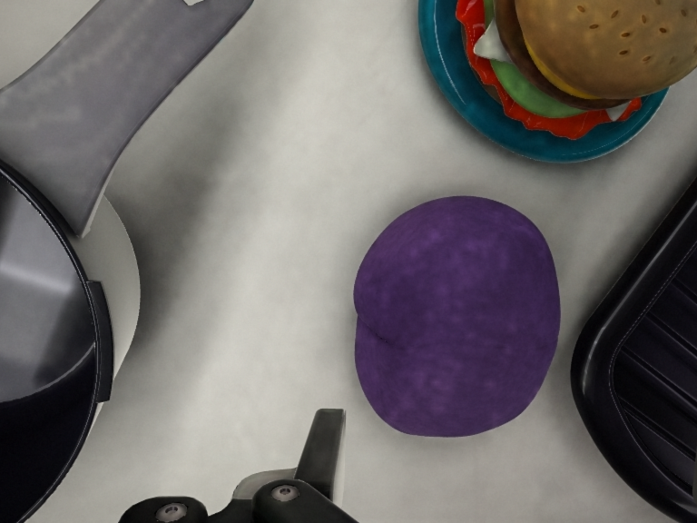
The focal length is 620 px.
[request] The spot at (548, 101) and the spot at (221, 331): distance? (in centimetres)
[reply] 14.2 centimetres.
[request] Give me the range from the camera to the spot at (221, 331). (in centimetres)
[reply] 23.3 centimetres.
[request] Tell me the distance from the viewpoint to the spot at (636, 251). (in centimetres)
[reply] 24.9 centimetres.
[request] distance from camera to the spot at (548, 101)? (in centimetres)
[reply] 20.0 centimetres.
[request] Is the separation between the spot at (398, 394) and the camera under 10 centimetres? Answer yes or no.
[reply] No.
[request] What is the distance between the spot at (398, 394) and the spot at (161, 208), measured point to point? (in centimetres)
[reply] 10.6 centimetres.
